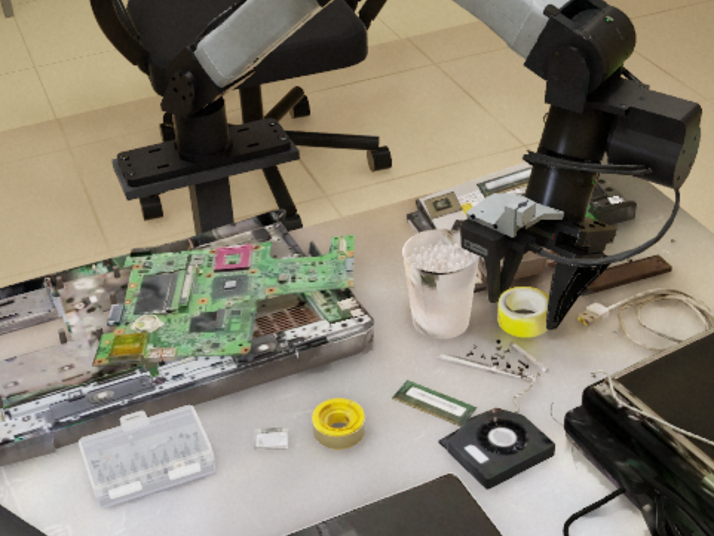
The green laptop motherboard at <174, 285> lies at roughly 1.089 metres from the camera.
The distance between the lens and the laptop chassis at <83, 400> is 0.960 metres.
Measured from the camera, the translucent cup at <440, 308> is 1.021 metres away.
The camera is separated from the black cooling fan at <498, 455> by 0.913 metres.
In terms of distance to the camera, between pixel <297, 48> and the clear plastic parts box at <134, 461> the larger belongs to pixel <297, 48>.
